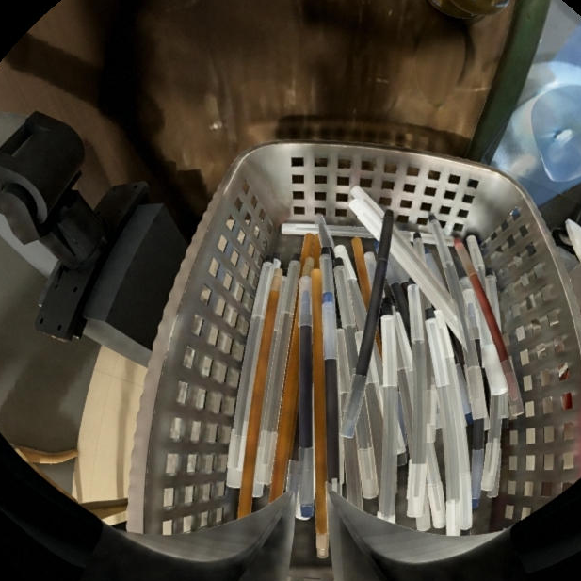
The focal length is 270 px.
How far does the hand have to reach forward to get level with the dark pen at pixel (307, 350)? Approximately 6.9 cm.
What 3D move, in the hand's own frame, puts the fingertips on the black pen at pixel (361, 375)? In the end effector's own frame, reaching the black pen at pixel (361, 375) takes a move of 2.6 cm right, 3.1 cm up and 5.2 cm forward.
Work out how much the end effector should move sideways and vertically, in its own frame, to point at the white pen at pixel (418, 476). To line the gripper up with the white pen at pixel (418, 476) in its own frame, it should move 5.6 cm right and 1.5 cm down.
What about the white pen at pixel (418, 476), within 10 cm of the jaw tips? yes
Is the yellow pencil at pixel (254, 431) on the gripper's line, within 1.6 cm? no
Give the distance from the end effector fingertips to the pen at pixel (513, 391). Estimated at 12.0 cm.
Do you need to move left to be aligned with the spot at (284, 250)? yes
